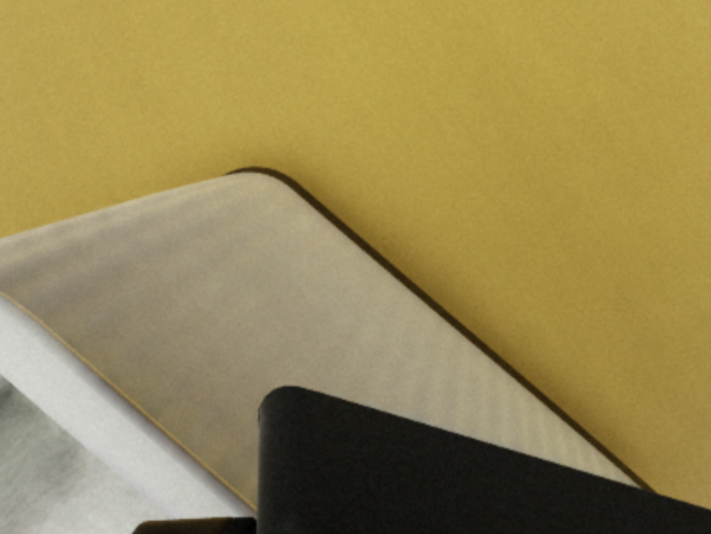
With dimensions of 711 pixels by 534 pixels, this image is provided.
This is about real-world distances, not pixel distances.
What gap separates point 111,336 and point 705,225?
168mm

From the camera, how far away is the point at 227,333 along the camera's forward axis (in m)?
0.154

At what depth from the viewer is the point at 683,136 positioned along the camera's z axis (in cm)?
24.9

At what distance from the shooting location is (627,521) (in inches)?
2.52

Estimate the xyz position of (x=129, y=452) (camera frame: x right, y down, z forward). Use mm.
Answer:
(-20, 17, 107)

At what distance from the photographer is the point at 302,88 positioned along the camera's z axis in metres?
0.257

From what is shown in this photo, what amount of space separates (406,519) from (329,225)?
7.72 inches

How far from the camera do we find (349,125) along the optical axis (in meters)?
0.258

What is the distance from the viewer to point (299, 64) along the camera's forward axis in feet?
0.837

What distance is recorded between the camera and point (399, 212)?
0.858 ft

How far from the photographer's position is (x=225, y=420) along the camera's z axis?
13.2 cm

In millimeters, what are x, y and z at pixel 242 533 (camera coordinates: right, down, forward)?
(-6, 14, 64)

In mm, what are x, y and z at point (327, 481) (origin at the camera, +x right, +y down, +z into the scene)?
(-1, 11, 59)

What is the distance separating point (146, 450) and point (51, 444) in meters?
0.126

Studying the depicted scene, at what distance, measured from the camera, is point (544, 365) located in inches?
10.51
